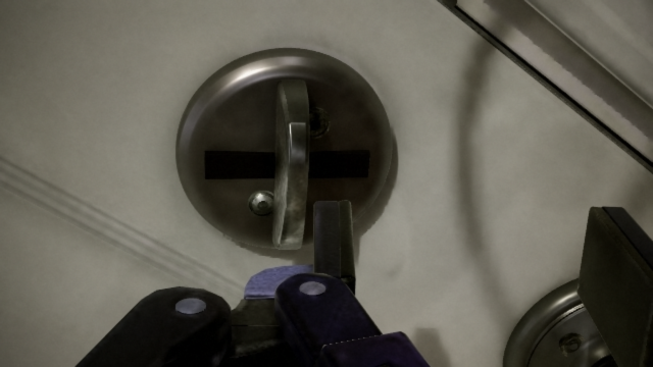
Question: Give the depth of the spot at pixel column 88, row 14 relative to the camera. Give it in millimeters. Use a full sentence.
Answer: The spot at pixel column 88, row 14 has a depth from the camera of 205 mm.

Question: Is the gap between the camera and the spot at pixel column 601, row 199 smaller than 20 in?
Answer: yes

